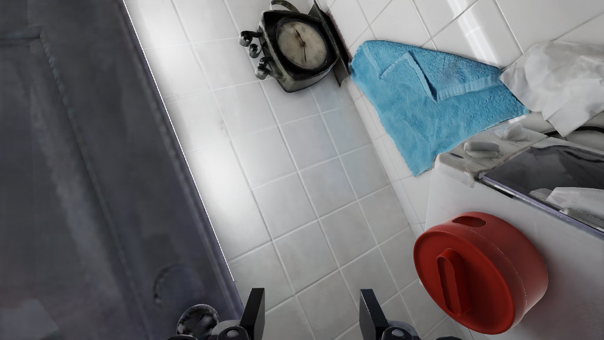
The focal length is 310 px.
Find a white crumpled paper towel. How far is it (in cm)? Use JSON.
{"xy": [561, 82], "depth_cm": 40.4}
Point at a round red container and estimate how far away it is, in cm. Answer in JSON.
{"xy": [505, 262], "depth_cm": 29.5}
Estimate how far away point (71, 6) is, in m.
0.277
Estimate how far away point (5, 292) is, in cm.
21.1
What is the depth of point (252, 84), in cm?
68.0
